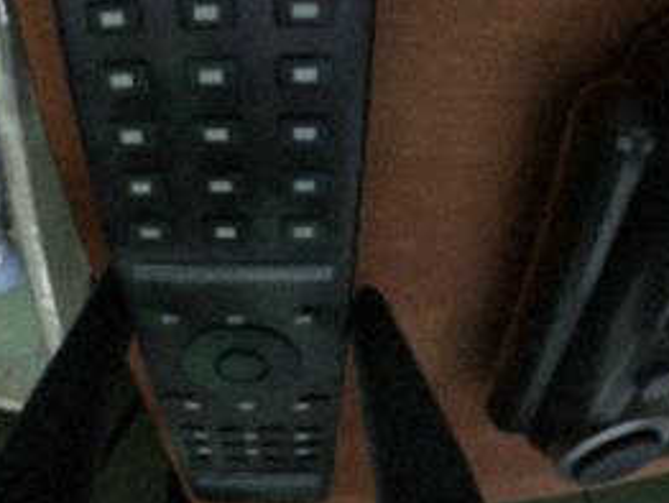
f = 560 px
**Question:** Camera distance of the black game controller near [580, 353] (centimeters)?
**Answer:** 11.8 centimeters.

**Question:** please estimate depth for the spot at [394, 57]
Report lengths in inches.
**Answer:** 3.8 inches.

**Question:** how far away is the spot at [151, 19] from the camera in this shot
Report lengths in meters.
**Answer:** 0.065 meters.

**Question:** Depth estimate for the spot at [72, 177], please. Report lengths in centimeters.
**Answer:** 10.8 centimeters.

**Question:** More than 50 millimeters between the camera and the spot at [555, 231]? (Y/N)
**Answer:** Y.

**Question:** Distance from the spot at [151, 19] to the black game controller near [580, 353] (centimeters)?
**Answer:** 11.0 centimeters.

